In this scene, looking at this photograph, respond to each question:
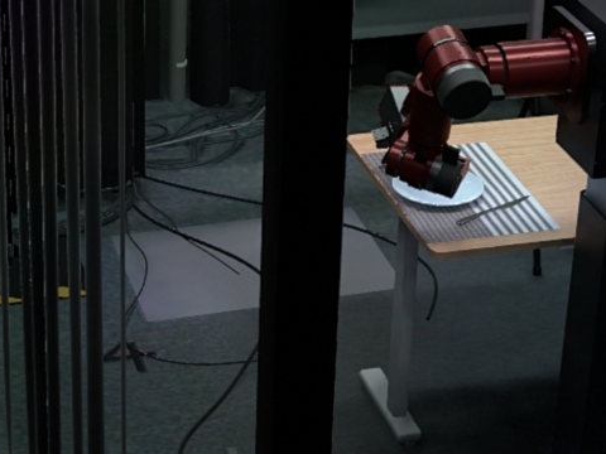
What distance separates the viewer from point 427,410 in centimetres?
464.5

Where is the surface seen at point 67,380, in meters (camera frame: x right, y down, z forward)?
(-0.575, 0.375, 4.709)

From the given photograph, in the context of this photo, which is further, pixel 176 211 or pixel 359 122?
pixel 359 122

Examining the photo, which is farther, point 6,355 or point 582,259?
point 582,259

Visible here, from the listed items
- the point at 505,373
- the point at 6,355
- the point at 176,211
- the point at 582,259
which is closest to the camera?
the point at 6,355

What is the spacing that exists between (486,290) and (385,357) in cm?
46.3

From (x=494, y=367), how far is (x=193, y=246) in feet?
3.227

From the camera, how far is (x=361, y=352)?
15.998ft

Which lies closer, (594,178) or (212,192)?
(594,178)

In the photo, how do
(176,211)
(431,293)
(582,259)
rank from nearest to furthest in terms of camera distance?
(582,259) → (431,293) → (176,211)

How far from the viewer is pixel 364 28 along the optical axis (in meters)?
6.105

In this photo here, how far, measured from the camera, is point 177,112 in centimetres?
616.1

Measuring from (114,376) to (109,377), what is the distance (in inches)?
0.53

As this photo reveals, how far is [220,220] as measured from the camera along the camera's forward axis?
18.053ft

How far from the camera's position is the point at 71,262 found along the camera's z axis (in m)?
2.791

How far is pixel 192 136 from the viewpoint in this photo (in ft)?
19.564

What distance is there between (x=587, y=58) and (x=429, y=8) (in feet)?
8.362

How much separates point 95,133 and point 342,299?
8.792 ft

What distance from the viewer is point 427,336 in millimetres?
4961

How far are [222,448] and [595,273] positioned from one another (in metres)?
1.044

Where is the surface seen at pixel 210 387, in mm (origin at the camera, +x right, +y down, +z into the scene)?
(-226, 392, 4702)

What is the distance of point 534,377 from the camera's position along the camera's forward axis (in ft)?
15.738

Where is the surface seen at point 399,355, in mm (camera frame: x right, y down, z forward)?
(223, 296, 4459)
